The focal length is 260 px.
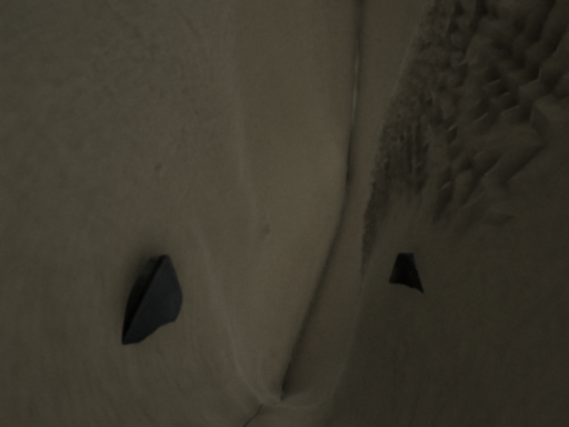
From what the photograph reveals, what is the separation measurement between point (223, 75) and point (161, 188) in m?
0.078

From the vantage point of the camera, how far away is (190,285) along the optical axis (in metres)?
0.091

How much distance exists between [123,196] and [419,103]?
13.3 centimetres

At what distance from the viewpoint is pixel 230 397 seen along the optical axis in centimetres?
8.6

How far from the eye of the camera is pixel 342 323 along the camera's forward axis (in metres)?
0.228

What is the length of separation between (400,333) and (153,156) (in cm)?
9.3

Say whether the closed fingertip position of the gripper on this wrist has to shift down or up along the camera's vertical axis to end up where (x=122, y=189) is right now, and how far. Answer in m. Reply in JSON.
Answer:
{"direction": "up", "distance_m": 0.024}

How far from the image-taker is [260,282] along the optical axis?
0.240 m

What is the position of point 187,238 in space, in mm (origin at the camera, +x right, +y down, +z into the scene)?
(-39, 10, 96)

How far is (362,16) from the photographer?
0.197 metres

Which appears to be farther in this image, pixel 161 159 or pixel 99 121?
pixel 161 159

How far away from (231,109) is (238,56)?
0.041 meters

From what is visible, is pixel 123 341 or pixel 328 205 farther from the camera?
pixel 328 205

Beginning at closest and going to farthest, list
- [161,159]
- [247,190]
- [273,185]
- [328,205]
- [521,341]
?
[521,341]
[161,159]
[247,190]
[273,185]
[328,205]

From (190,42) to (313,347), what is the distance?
0.943ft

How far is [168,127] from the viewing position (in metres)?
0.084

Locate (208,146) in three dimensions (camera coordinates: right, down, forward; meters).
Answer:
(-0.038, -0.034, 0.121)

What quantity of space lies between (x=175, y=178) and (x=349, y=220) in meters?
0.294

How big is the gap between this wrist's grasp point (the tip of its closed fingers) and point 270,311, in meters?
0.196

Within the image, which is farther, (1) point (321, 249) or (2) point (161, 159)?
(1) point (321, 249)

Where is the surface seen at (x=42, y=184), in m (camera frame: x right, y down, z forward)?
(-0.047, -0.006, 0.034)

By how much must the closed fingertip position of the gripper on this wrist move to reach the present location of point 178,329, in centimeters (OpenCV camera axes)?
(-3.5, 2.1, -1.3)

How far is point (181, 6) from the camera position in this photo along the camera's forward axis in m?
0.073

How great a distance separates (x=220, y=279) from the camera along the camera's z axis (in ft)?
0.486

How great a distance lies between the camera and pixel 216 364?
0.292ft

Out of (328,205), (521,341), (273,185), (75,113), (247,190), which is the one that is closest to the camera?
(521,341)

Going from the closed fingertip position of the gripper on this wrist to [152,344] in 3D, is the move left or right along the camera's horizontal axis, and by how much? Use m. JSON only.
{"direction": "left", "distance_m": 0.035}
